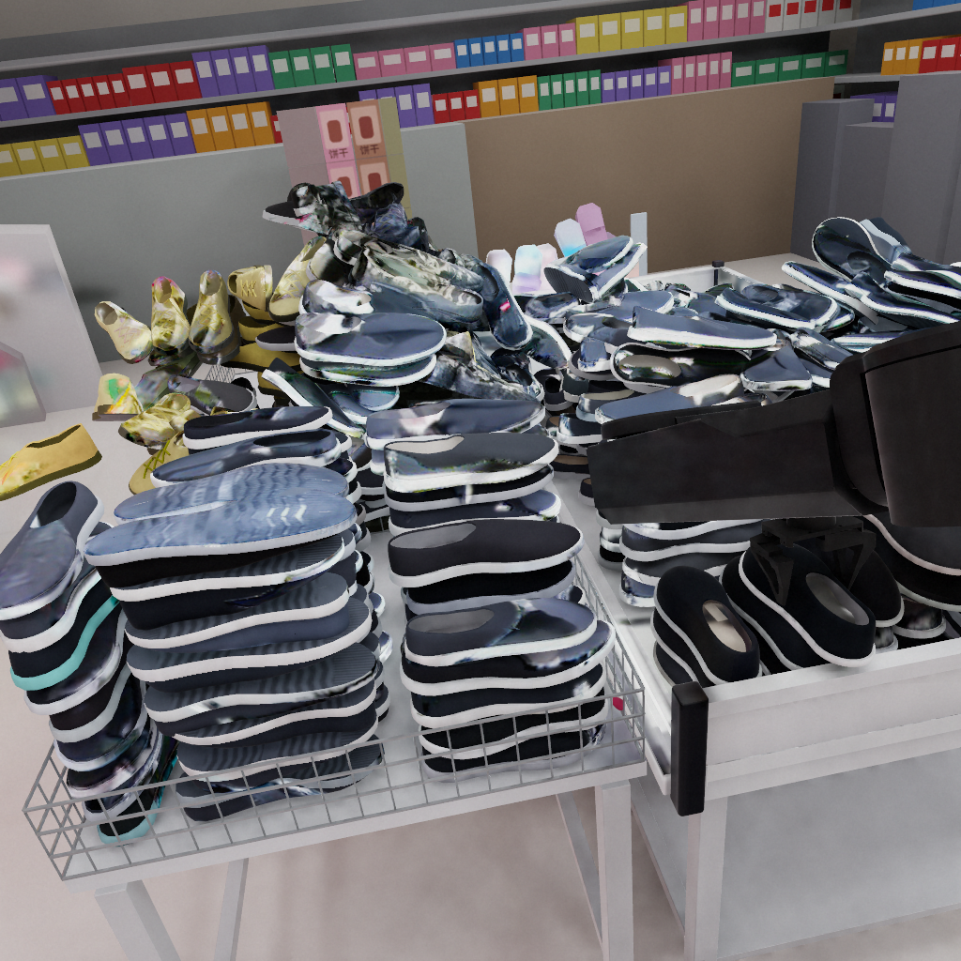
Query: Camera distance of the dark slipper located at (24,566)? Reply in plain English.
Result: Its depth is about 840 millimeters.
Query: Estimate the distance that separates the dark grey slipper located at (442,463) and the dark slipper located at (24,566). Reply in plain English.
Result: roughly 525 millimeters
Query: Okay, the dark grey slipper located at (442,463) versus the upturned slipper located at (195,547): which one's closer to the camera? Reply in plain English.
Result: Closer: the upturned slipper
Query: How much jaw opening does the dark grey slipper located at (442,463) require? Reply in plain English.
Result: About 78 millimeters, judging by the image.
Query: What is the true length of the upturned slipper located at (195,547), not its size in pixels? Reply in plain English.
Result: Roughly 276 millimeters.
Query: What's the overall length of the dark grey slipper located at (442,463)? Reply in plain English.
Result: Maybe 256 millimeters.
